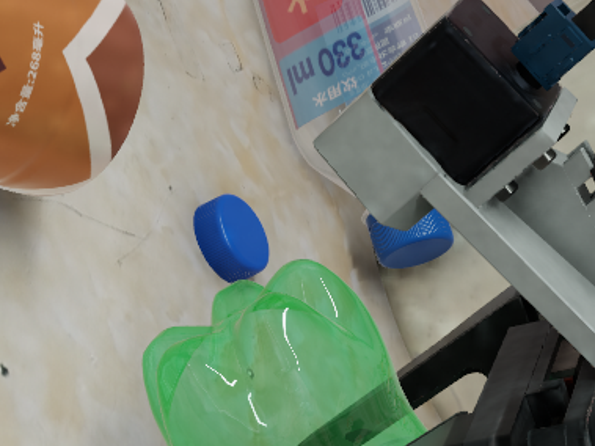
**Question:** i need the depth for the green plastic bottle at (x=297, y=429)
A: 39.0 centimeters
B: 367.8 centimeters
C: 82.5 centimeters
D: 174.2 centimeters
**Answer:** A

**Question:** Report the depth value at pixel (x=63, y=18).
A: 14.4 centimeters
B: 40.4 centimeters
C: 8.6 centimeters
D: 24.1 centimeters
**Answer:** B

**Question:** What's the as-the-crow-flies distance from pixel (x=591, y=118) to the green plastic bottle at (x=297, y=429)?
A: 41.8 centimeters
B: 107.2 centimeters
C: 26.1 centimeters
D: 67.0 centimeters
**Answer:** C

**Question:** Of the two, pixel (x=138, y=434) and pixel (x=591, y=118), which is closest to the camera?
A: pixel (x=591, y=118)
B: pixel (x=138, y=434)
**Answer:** B

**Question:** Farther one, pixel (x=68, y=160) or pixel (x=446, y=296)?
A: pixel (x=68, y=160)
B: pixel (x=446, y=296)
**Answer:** B

